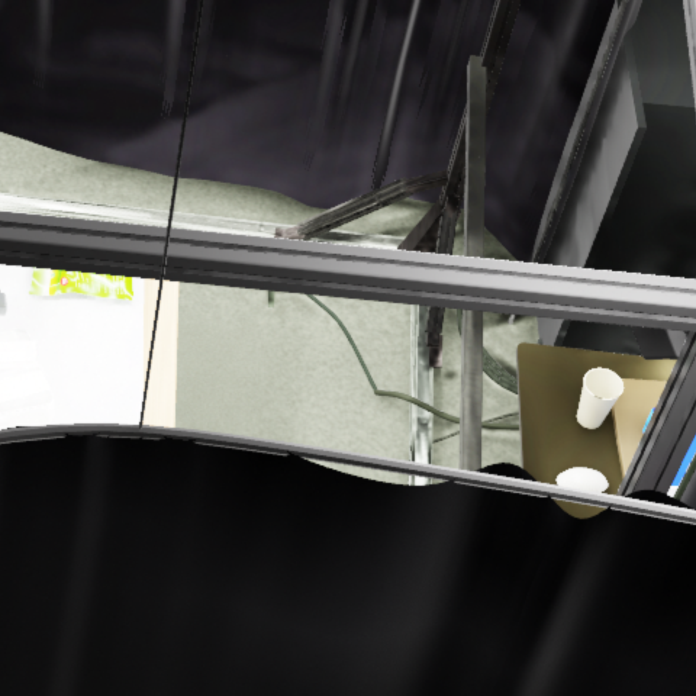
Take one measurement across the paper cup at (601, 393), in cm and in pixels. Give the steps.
Real size ≈ 13.2 cm
Edge pixels: (594, 429), (606, 369)
Apparent size = √((606 − 594)² + (429 − 369)²) = 61 px
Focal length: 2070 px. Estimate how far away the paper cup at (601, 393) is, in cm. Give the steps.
Distance = focal length × real size / apparent size = 2070 × 13.2 / 61 = 447.9 cm
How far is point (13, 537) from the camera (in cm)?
245.6
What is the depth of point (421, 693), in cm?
273.6
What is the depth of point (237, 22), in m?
5.316
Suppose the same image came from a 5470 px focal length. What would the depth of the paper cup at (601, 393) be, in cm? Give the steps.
Distance = focal length × real size / apparent size = 5470 × 13.2 / 61 = 1183.7 cm
